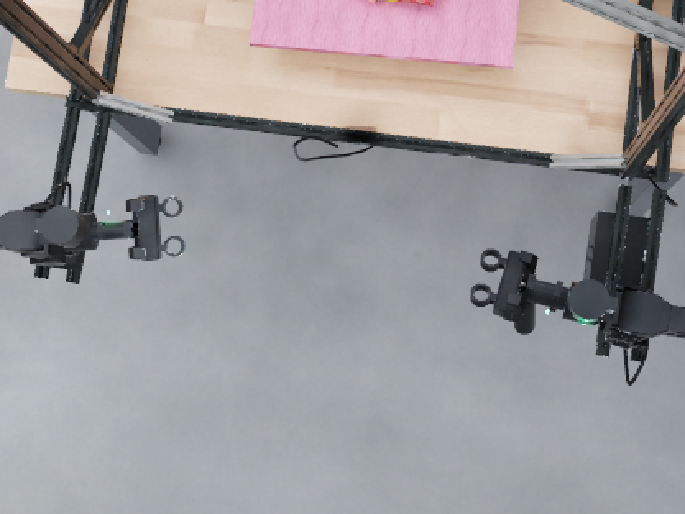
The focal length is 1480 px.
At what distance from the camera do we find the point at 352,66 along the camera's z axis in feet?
8.048

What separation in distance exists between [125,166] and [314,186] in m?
0.439

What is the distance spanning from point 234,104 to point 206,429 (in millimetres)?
1063

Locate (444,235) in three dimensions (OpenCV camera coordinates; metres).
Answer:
(0.226, -0.049, 3.308)

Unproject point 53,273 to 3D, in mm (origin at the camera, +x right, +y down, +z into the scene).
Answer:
(-661, 37, 3363)

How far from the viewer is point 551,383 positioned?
325.9cm

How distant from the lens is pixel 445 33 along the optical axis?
2346mm

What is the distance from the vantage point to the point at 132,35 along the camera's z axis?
2486mm

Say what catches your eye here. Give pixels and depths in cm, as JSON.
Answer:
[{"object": "board", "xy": [280, 5], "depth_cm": 237.0}]

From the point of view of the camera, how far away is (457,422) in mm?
3265

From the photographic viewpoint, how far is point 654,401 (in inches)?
127.57

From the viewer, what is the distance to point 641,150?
2115 mm

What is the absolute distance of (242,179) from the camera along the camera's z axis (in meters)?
3.353

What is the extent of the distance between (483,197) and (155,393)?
0.854 m
